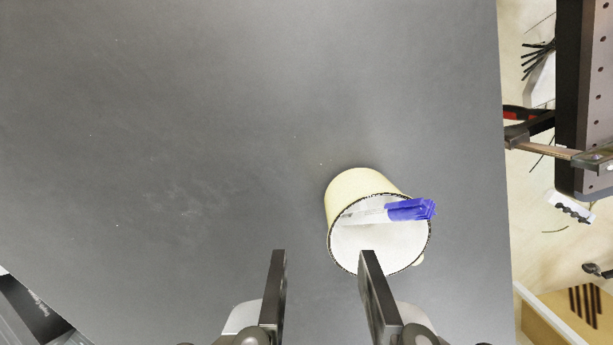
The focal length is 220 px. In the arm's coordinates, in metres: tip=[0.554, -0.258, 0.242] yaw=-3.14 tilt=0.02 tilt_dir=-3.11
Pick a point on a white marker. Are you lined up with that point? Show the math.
White marker: at (358, 216)
Where the gripper would land: (310, 162)
Offset right in the image ≈ 0.049 m
Offset up in the image ≈ -0.041 m
Image right, in the arm's axes = (cos(yaw), sin(yaw)) = (cos(-3.14), sin(-3.14)) = (-1.000, -0.002)
Image up, in the arm's axes = (-sin(yaw), cos(yaw)) = (0.002, -1.000)
Move = offset right × image right + offset up × image up = 0.049 × (-1.000, -0.002) + (-0.041) × (0.002, -1.000) = (-0.049, 0.041) m
Target = tip + move = (0.554, -0.258) + (-0.049, 0.041) = (0.505, -0.217) m
Length of the move = √((-0.049)² + 0.041²) = 0.064 m
Lined up (within 0.02 m)? 0.064 ≥ 0.02, so no
